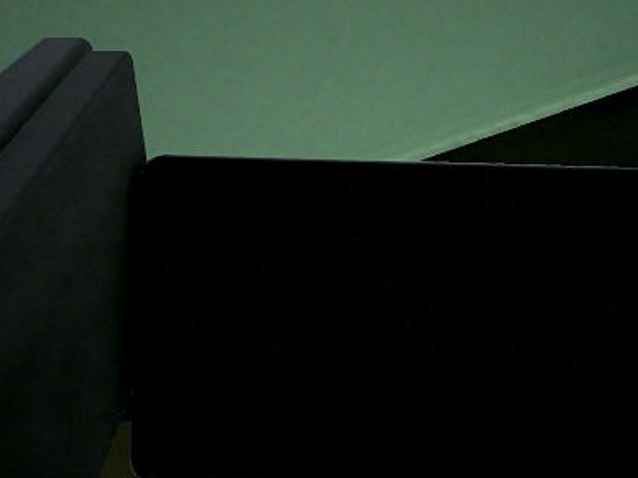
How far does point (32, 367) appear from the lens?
0.051 m

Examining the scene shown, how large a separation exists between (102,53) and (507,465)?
4.3 centimetres

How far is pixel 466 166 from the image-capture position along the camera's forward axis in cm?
7.2

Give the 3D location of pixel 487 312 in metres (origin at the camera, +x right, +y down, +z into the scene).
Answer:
(0.013, 0.006, 0.070)

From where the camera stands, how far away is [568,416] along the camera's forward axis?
6.9 cm

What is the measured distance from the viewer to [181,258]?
7.2cm

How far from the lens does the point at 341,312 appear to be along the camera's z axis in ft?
0.232

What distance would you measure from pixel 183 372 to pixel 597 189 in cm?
3.4

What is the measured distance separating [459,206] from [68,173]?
2.9 cm

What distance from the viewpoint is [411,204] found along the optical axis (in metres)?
0.071

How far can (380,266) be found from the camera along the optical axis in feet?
0.232

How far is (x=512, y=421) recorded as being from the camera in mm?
69

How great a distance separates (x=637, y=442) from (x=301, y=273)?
28 mm

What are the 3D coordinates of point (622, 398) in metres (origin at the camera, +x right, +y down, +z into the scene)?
(0.023, 0.012, 0.069)
